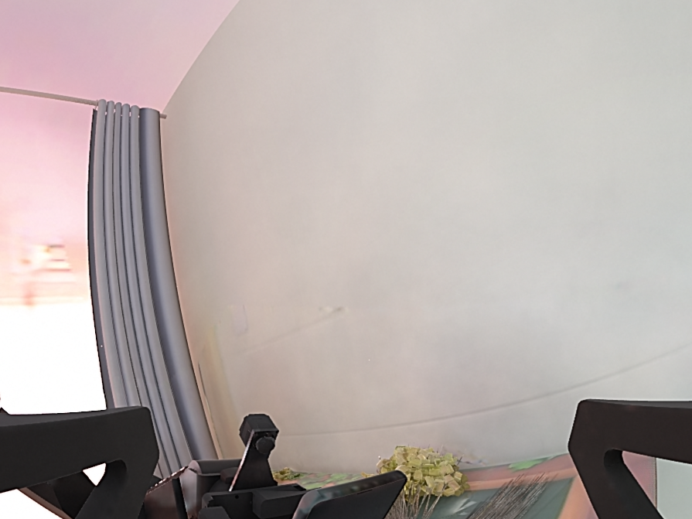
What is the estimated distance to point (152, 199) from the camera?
150.0 centimetres

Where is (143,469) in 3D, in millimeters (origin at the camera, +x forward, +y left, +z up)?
(66, 44, -46)

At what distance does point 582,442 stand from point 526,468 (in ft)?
2.21

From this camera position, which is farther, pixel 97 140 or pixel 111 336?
pixel 97 140

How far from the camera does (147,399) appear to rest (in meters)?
1.18

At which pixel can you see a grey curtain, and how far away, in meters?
[124,145], 1.474 meters

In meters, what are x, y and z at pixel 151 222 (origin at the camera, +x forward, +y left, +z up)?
(1.462, 0.836, 0.154)

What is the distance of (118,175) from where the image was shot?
1407 millimetres

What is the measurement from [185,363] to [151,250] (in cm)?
48.4

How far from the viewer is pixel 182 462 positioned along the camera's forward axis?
1172 millimetres

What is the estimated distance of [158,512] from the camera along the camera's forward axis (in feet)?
1.23

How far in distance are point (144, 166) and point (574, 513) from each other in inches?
73.35

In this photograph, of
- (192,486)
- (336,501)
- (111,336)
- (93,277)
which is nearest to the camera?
(336,501)

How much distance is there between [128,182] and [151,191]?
0.385 feet

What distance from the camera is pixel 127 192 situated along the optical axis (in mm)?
1419

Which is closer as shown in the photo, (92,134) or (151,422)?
(151,422)

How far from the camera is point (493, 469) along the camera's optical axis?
0.63 metres

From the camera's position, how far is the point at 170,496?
0.37 meters
